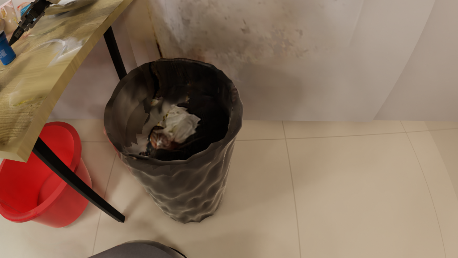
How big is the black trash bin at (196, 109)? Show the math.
Real span ≈ 35.8 cm
Opposite edges: (103, 118), (232, 153)
Apparent span = √((232 − 103)² + (153 − 118)²) = 134 px
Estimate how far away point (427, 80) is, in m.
0.835
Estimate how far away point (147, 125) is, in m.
0.687
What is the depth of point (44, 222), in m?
0.620
